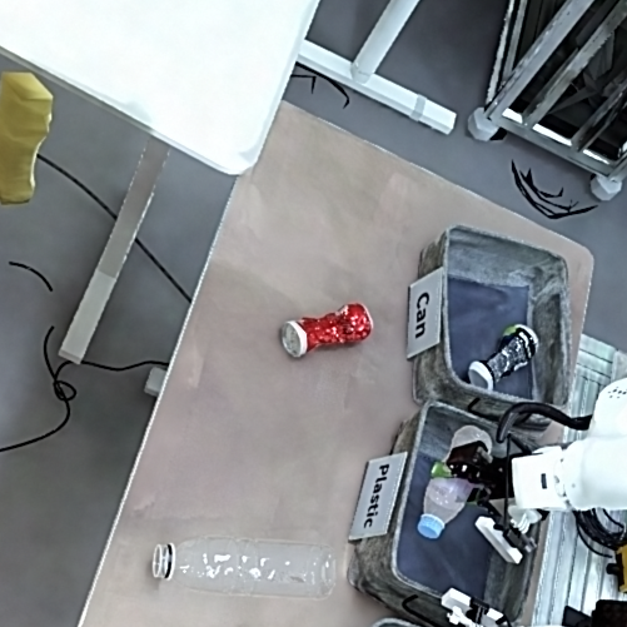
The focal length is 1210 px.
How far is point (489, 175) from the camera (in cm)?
319.2
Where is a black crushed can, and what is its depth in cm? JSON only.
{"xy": [522, 346], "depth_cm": 187.2}
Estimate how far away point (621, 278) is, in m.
3.278
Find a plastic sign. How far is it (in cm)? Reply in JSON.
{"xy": [381, 488], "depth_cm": 168.8}
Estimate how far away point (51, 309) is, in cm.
252.4
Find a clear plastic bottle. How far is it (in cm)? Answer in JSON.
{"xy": [299, 571], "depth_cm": 156.3}
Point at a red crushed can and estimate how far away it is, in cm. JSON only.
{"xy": [297, 333], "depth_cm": 172.0}
